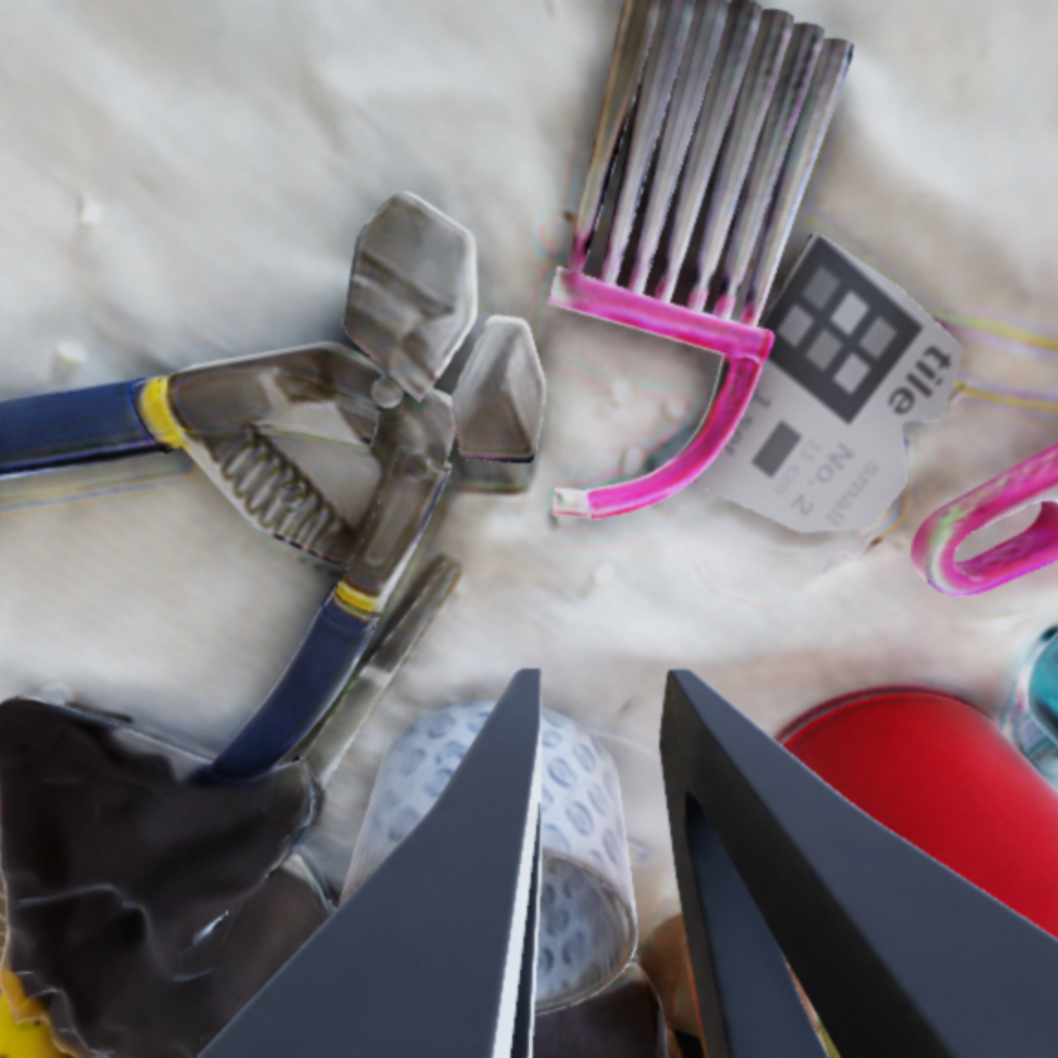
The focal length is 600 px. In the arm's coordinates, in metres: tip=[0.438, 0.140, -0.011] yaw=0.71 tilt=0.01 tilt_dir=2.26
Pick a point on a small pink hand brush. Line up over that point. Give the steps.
Small pink hand brush: at (796, 92)
Spot straight below the gripper: (573, 470)
Gap right in the picture ≈ 0.040 m
Gap up in the picture ≈ 0.082 m
Picture right, in the arm's axes = (cos(yaw), sin(yaw)) = (cos(0.71), sin(0.71)) = (0.758, 0.652)
Picture up, in the arm's axes = (-sin(yaw), cos(yaw)) = (-0.652, 0.758)
Move = gap right * picture right + gap up * picture up = 0.040 * (0.758, 0.652) + 0.082 * (-0.652, 0.758) = (-0.023, 0.088) m
Target = tip + move = (0.438, 0.140) + (-0.023, 0.088) = (0.415, 0.228) m
Length of the move = sqrt((-0.023)^2 + 0.088^2) = 0.091 m
Already lined up (within 0.02 m)? 0.091 >= 0.02, so no
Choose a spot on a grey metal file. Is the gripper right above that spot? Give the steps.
Grey metal file: at (359, 697)
Spot straight below the gripper: (573, 470)
Gap right in the picture ≈ -0.066 m
Gap up in the picture ≈ -0.074 m
Picture right, in the arm's axes = (cos(yaw), sin(yaw)) = (cos(0.71), sin(0.71)) = (0.758, 0.652)
Picture up, in the arm's axes = (-sin(yaw), cos(yaw)) = (-0.652, 0.758)
Move = gap right * picture right + gap up * picture up = -0.066 * (0.758, 0.652) + (-0.074) * (-0.652, 0.758) = (-0.002, -0.099) m
Target = tip + move = (0.438, 0.140) + (-0.002, -0.099) = (0.436, 0.041) m
Length of the move = sqrt((-0.002)^2 + (-0.099)^2) = 0.099 m
Lined up (within 0.02 m)? 0.099 >= 0.02, so no
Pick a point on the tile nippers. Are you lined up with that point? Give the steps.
Tile nippers: at (357, 471)
Spot straight below the gripper: (573, 470)
Gap right in the picture ≈ -0.054 m
Gap up in the picture ≈ 0.004 m
Picture right, in the arm's axes = (cos(yaw), sin(yaw)) = (cos(0.71), sin(0.71)) = (0.758, 0.652)
Picture up, in the arm's axes = (-sin(yaw), cos(yaw)) = (-0.652, 0.758)
Move = gap right * picture right + gap up * picture up = -0.054 * (0.758, 0.652) + 0.004 * (-0.652, 0.758) = (-0.044, -0.032) m
Target = tip + move = (0.438, 0.140) + (-0.044, -0.032) = (0.394, 0.108) m
Length of the move = sqrt((-0.044)^2 + (-0.032)^2) = 0.054 m
Lined up (within 0.02 m)? 0.054 >= 0.02, so no
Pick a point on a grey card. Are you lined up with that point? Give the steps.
Grey card: at (847, 438)
Spot straight below the gripper: (573, 470)
Gap right in the picture ≈ 0.069 m
Gap up in the picture ≈ 0.011 m
Picture right, in the arm's axes = (cos(yaw), sin(yaw)) = (cos(0.71), sin(0.71)) = (0.758, 0.652)
Picture up, in the arm's axes = (-sin(yaw), cos(yaw)) = (-0.652, 0.758)
Move = gap right * picture right + gap up * picture up = 0.069 * (0.758, 0.652) + 0.011 * (-0.652, 0.758) = (0.045, 0.053) m
Target = tip + move = (0.438, 0.140) + (0.045, 0.053) = (0.483, 0.193) m
Length of the move = sqrt(0.045^2 + 0.053^2) = 0.070 m
Lined up (within 0.02 m)? 0.070 >= 0.02, so no
